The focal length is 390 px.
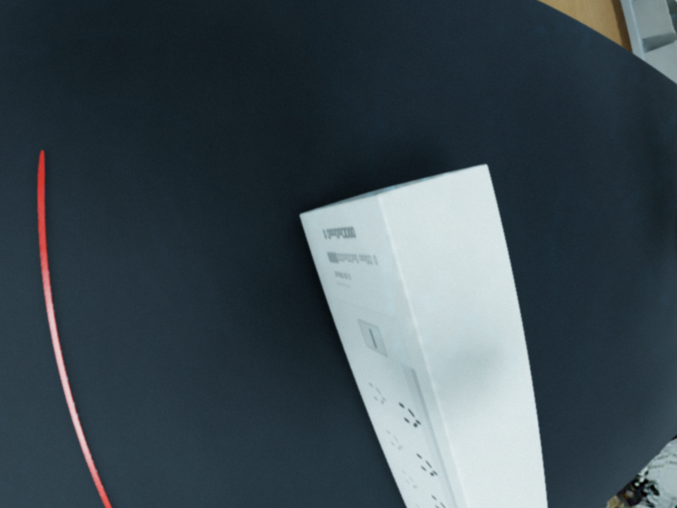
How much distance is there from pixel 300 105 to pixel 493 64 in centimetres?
18.9

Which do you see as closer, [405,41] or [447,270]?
[447,270]

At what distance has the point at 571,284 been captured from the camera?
357mm

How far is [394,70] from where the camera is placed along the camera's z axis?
0.909 feet

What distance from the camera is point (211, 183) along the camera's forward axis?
0.774 ft

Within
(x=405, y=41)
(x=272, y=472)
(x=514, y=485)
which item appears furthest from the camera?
(x=405, y=41)

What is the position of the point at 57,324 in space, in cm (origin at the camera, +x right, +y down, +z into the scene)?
(-17.7, 4.0, 20.2)

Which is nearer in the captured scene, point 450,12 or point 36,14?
point 36,14

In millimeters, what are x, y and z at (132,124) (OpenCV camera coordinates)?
(-130, -79, 216)

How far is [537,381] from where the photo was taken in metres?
0.34

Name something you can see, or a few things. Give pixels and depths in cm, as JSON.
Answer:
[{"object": "long white box", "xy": [395, 272], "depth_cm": 16.0}, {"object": "thin red strand", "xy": [75, 416], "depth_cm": 20.3}]

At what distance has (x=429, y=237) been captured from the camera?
0.16 metres

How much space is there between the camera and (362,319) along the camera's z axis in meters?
0.21

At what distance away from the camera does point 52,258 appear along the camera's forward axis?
0.659 feet

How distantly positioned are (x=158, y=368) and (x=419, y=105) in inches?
10.31

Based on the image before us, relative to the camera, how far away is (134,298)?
0.724 feet

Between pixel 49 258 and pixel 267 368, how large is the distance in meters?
0.16

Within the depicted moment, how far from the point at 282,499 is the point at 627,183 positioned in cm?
51.4
